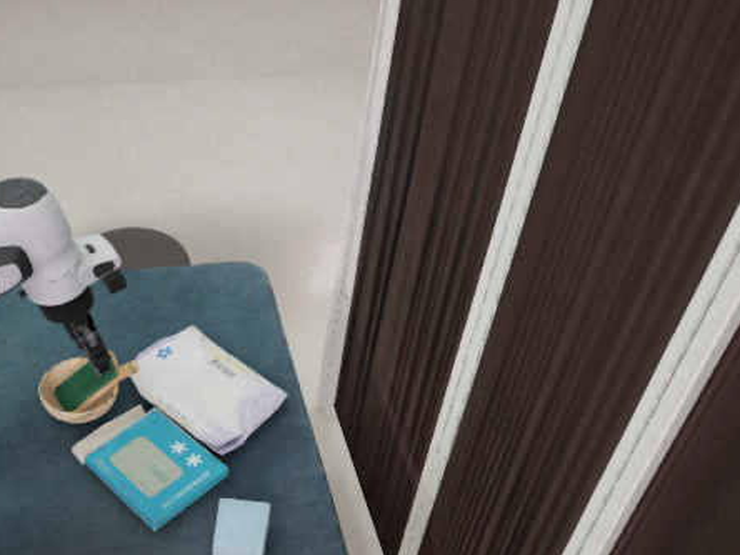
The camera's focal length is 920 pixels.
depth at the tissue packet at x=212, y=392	1.5 m
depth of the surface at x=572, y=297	1.0 m
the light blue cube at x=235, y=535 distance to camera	1.3 m
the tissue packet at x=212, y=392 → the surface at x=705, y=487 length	0.9 m
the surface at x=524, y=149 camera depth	1.2 m
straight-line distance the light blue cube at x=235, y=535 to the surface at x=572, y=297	0.6 m
